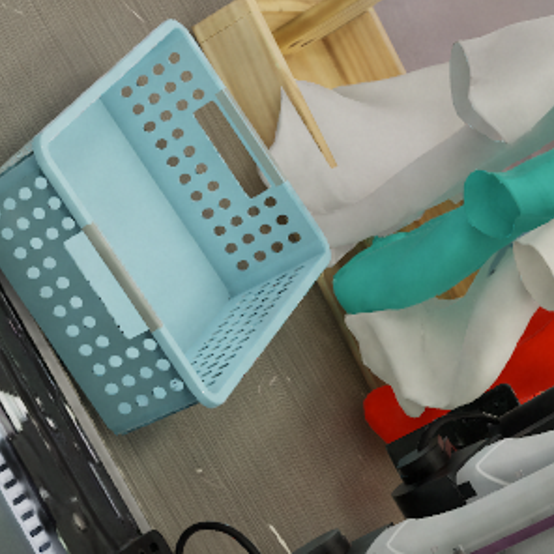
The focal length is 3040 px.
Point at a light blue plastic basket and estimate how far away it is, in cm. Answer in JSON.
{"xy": [109, 261], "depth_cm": 194.1}
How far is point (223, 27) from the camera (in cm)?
240.0
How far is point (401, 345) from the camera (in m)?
2.218
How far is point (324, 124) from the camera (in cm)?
240.5
